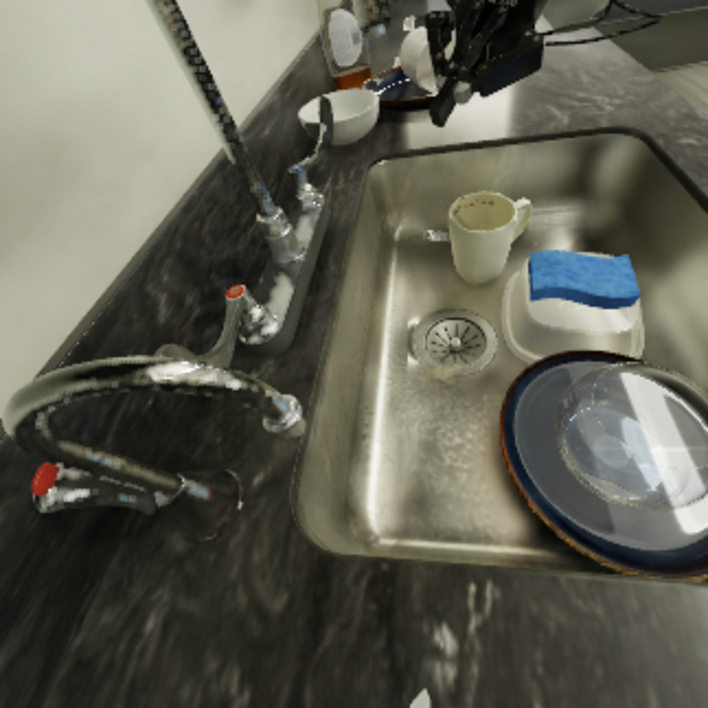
the cream mug at (492, 213) how wide My estimate is 9.5 cm.
Nearer to camera: the small faucet at (202, 514), or the blue sponge at (603, 283)? the small faucet
Report the depth value at the cream mug at (492, 213). Somewhere near 49.6 cm.
Please report the distance between the lens and the faucet handle at (321, 150). That's 41.8 cm.
Distance between the cream mug at (492, 213) and the small faucet at (202, 514) please I get 49.3 cm.
